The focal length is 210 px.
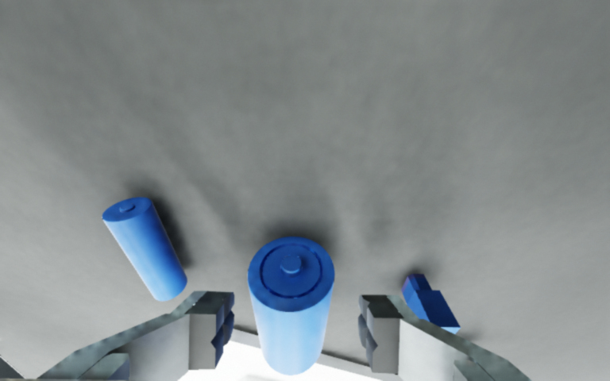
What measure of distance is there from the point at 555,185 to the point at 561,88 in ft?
0.133

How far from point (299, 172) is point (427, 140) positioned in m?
0.047

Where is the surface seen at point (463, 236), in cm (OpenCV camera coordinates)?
(7.5, 2.1, 9.7)

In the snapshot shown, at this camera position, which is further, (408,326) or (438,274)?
(438,274)

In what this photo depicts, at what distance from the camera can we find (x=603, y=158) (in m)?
0.075

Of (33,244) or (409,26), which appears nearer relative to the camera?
(409,26)

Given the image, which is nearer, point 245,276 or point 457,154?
point 457,154

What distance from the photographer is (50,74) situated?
6.1cm

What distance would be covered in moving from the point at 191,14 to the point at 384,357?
114 millimetres

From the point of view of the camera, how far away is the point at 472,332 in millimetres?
149

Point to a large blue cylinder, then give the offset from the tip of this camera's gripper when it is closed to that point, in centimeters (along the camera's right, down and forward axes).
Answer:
[295, 309], offset (0.0, -1.0, -1.7)

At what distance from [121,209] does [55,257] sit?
7.6 cm

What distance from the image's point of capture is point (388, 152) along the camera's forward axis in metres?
0.074

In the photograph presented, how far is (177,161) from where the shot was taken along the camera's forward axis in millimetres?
77

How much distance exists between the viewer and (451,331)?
8.8cm

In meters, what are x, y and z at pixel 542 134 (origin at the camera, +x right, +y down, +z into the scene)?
(0.081, -0.019, 0.071)

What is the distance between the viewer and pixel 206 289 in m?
0.121

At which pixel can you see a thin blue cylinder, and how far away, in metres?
[166, 278], 0.091 metres

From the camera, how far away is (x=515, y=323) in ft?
0.465
